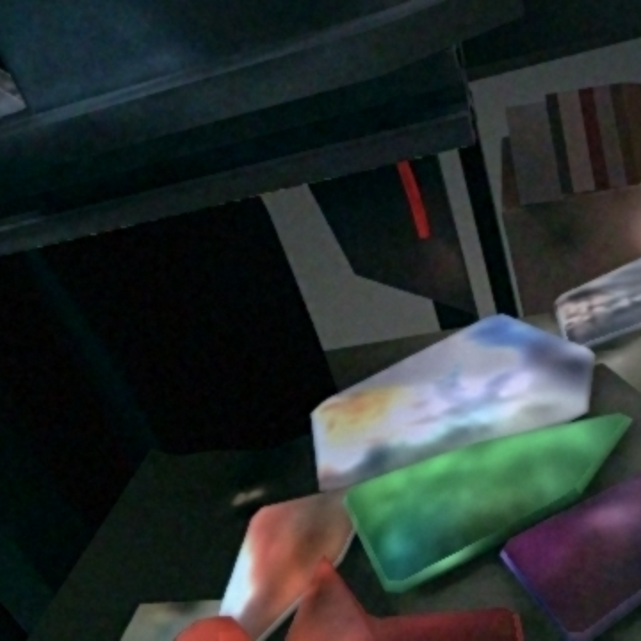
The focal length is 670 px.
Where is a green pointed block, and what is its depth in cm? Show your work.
Pixel: (558, 463)
Edge pixels: (363, 547), (631, 420)
Span in pixels = √((631 − 363)² + (547 − 420)²) = 297 px
Physical span ≈ 10.8 cm
Depth = focal length × physical span ÷ span in pixels = 670 × 10.8 ÷ 297 = 24.4 cm
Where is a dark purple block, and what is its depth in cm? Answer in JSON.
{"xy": [609, 565], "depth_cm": 19.1}
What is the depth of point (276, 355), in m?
0.465
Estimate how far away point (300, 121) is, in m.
0.142
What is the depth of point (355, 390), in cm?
31.7
